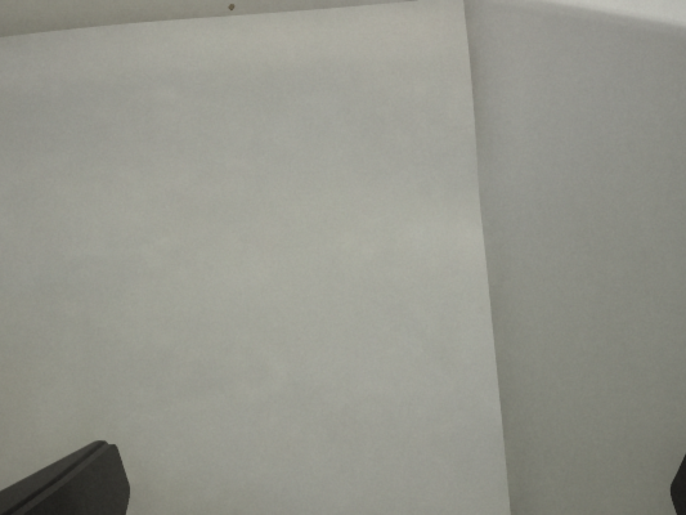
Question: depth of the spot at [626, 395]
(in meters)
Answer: 0.172 meters

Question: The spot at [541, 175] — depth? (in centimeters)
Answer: 17.2 centimeters

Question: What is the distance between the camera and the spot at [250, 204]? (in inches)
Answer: 6.8 inches

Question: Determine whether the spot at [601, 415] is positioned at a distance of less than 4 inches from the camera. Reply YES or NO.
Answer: NO

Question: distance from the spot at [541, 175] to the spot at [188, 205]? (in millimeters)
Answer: 74 millimeters

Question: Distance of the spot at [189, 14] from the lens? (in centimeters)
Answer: 17.5 centimeters

